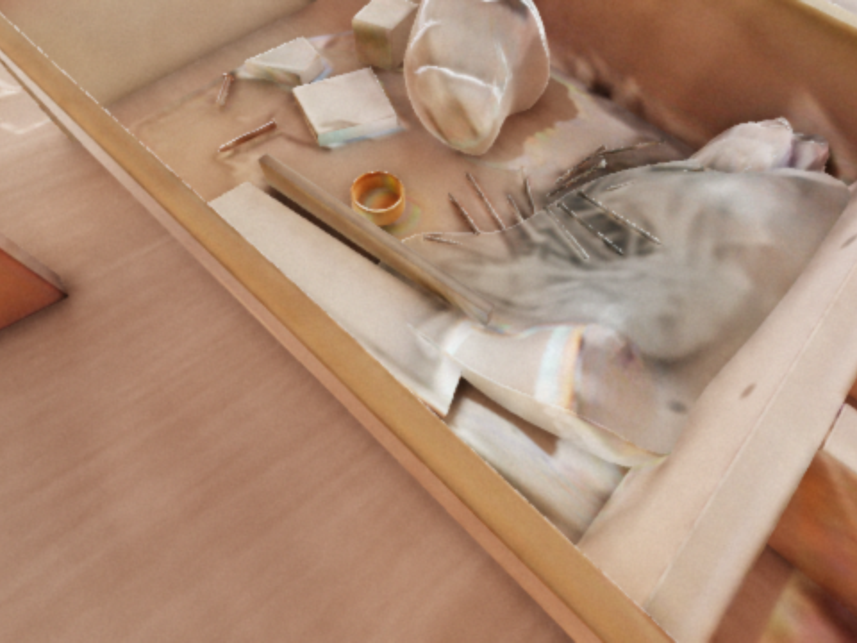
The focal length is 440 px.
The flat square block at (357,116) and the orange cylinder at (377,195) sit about 5cm from each other.
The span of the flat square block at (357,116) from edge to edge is 5cm.
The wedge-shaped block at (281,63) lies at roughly 27cm from the camera.
